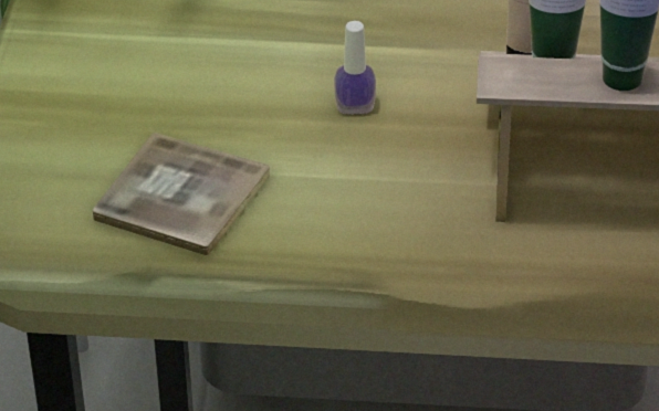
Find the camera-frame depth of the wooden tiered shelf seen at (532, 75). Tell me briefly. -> Estimated at 5.2 ft.
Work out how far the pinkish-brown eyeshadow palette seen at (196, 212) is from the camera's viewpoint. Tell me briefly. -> About 5.4 ft from the camera.
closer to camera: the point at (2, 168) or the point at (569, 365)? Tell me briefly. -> I'd say the point at (2, 168).
